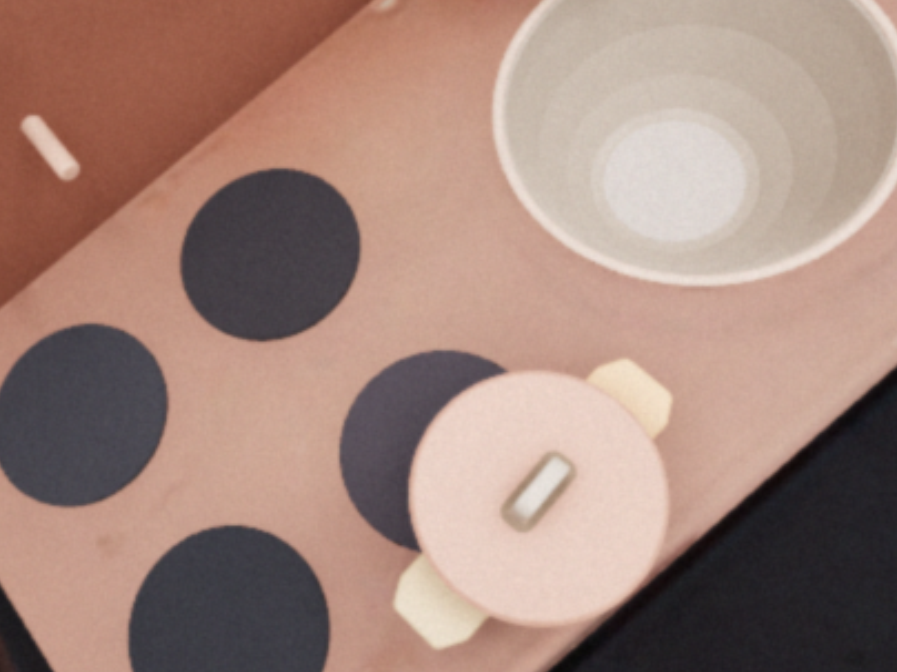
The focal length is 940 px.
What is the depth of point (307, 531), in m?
0.456
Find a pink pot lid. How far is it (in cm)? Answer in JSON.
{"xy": [556, 544], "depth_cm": 35.5}
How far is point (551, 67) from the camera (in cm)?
53.6
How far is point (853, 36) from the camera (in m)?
0.485
